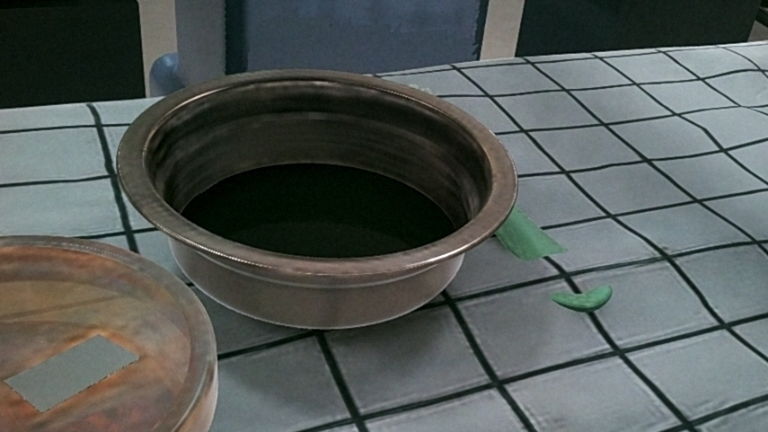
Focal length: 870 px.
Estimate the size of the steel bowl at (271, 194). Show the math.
Actual span ≈ 12.2 cm
Edge pixels: (127, 198), (516, 198)
Apparent span = 516 - 127 = 389 px
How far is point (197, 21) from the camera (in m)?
0.654
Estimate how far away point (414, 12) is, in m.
0.632
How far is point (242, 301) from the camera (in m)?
0.272
